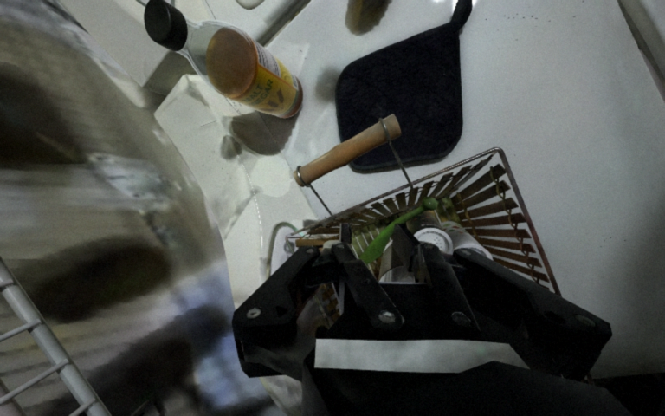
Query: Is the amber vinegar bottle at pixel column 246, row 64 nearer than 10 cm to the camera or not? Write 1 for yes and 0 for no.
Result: 0
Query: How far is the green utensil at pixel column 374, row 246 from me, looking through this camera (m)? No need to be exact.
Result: Approx. 0.32 m.
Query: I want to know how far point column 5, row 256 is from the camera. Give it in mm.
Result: Approx. 286 mm.
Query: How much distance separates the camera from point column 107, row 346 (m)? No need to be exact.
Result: Approx. 0.32 m.
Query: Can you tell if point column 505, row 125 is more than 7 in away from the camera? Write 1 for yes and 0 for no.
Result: 1
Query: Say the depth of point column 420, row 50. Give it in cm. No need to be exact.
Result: Approx. 25 cm.
